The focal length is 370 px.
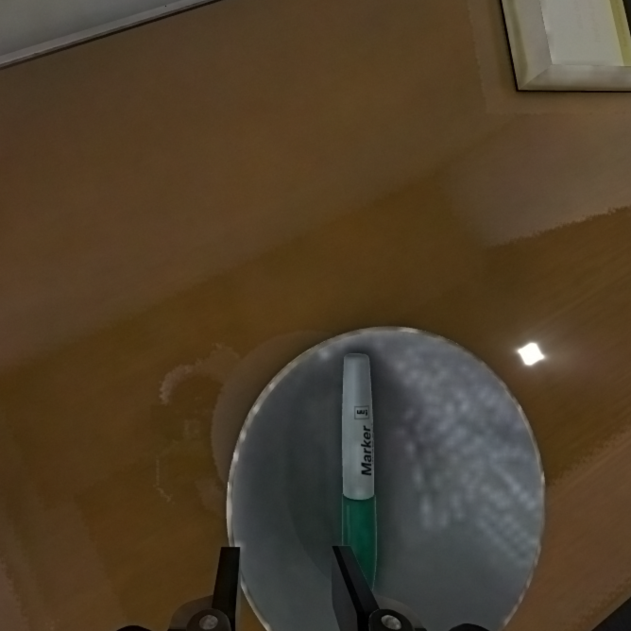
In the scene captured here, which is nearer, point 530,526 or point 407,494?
point 530,526

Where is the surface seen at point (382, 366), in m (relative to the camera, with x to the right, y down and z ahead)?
(0.040, 0.033, 0.270)

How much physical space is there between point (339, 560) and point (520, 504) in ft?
0.49

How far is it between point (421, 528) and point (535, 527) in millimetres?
66

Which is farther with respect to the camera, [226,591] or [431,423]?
[431,423]

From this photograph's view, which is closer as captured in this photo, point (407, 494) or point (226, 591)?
point (226, 591)

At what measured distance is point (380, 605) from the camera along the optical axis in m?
0.13

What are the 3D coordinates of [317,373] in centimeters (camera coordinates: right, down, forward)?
(-0.3, 3.8, 25.9)

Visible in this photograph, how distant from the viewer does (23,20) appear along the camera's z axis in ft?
0.65

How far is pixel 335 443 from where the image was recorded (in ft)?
0.89

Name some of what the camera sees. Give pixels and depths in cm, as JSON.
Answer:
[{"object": "green marker", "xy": [364, 463], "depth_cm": 24.1}, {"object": "book", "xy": [585, 4], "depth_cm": 33.1}]

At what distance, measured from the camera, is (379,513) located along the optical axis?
0.907 ft

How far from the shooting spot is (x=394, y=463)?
0.28 metres

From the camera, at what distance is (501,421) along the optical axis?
0.25 m

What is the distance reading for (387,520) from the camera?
276mm

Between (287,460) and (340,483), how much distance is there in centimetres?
4.1

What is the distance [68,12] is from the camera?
213 mm

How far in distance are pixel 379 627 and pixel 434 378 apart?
0.17m
